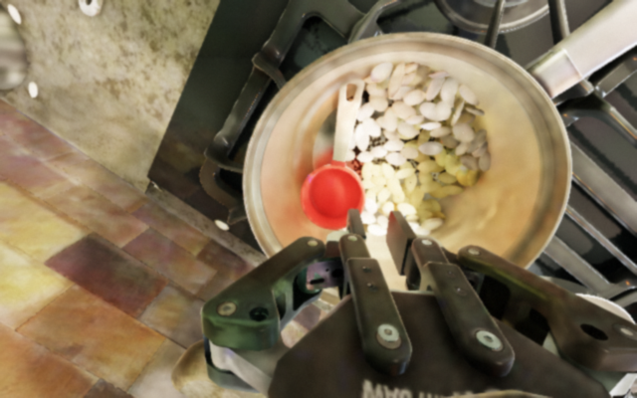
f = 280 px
To line the gripper up with the black stovetop at pixel (293, 22), it should move 2.3 inches to the left and 5.2 inches up.
In gripper coordinates, the vertical delta from the gripper's pointing axis to the red cup at pixel (330, 180) is 0.1 inches up.
The sideways and vertical offset from the gripper's axis to the surface at (390, 274) is 1.0 inches to the right and 2.5 inches down.
The distance separating the surface at (181, 30) from the fingertips is 10.7 inches.
The off-center distance of the red cup at pixel (330, 180) from the gripper centerline is 1.0 inches to the left.
The surface at (42, 153) lies to the gripper's left.
The depth of the red cup at pixel (330, 180) is 9.7 inches.
